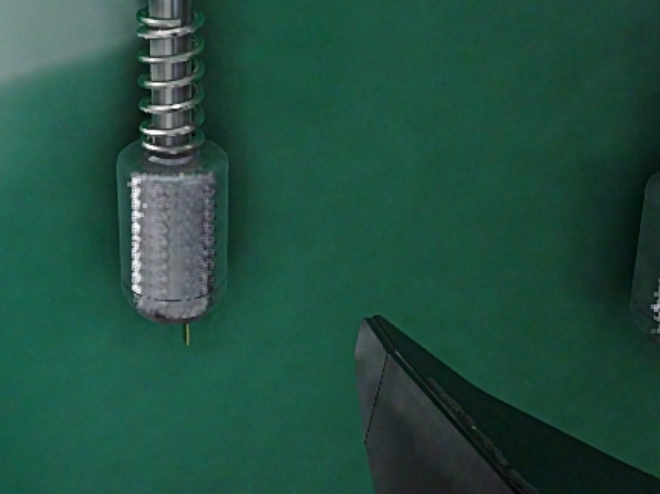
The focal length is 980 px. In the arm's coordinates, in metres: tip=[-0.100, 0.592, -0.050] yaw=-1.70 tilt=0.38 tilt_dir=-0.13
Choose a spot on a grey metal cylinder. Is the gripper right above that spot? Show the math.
Grey metal cylinder: at (176, 263)
Going straight down, the gripper lands at: (165, 199)
Gap right in the image ≈ 0.002 m
Gap up in the image ≈ -0.013 m
Image right, in the arm's axes = (cos(yaw), sin(yaw)) = (cos(-1.70), sin(-1.70)) = (-0.129, -0.992)
Image up, in the arm's axes = (-sin(yaw), cos(yaw)) = (0.992, -0.129)
Move = gap right · image right + gap up · image up = 0.002 · (-0.129, -0.992) + (-0.013) · (0.992, -0.129) = (-0.013, 0.000) m
New position = tip + move = (-0.100, 0.592) + (-0.013, 0.000) = (-0.113, 0.592) m
Length of the move = √((-0.013)² + 0.000²) = 0.013 m
Lined up (within 0.02 m)? 0.013 < 0.02, so yes
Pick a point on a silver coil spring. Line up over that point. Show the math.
Silver coil spring: at (152, 58)
Going straight down, the gripper lands at: (165, 199)
Gap right in the image ≈ -0.002 m
Gap up in the image ≈ 0.025 m
Image right, in the arm's axes = (cos(yaw), sin(yaw)) = (cos(-1.70), sin(-1.70)) = (-0.129, -0.992)
Image up, in the arm's axes = (-sin(yaw), cos(yaw)) = (0.992, -0.129)
Move = gap right · image right + gap up · image up = -0.002 · (-0.129, -0.992) + 0.025 · (0.992, -0.129) = (0.025, -0.001) m
New position = tip + move = (-0.100, 0.592) + (0.025, -0.001) = (-0.075, 0.591) m
Length of the move = √(0.025² + (-0.001)²) = 0.025 m
Lined up to begin with (within 0.02 m)? 0.025 ≥ 0.02, so no
